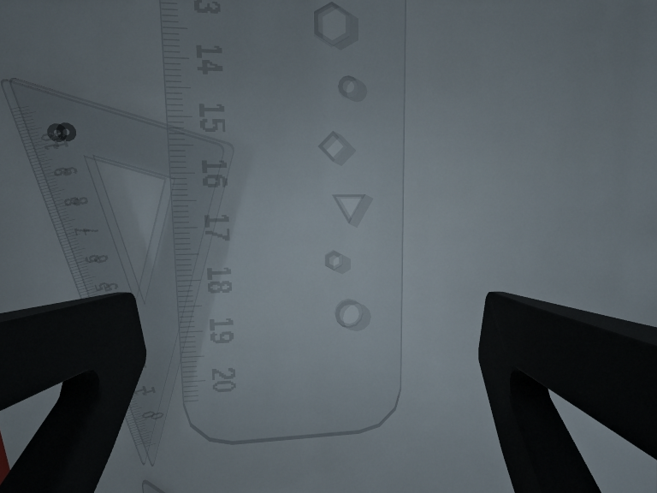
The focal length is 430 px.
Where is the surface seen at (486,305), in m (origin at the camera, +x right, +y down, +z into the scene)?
(0.028, 0.010, 0.075)

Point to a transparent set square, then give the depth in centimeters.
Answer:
[41,185], 14.5 centimeters

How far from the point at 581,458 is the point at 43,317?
72 mm

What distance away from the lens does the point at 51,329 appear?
5.6 centimetres

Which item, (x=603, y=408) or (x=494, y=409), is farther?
(x=494, y=409)

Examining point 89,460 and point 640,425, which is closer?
point 640,425

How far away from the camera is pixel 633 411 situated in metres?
0.038

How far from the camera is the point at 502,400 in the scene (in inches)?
2.64

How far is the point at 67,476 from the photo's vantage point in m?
0.060

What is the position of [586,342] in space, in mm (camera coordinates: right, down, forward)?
(28, 10, 45)

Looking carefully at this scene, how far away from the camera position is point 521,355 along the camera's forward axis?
0.060 m

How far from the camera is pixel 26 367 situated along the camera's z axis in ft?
0.172

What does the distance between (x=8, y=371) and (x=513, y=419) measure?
0.066m

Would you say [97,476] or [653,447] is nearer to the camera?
[653,447]

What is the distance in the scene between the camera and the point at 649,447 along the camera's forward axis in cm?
3.6

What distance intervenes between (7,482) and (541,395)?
0.075 m

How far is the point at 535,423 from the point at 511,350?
11 millimetres

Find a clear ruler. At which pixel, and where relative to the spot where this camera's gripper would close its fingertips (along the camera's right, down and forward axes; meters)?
(241, 236), offset (-0.013, -0.016, 0.003)

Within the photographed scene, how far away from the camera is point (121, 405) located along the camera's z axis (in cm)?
7.3
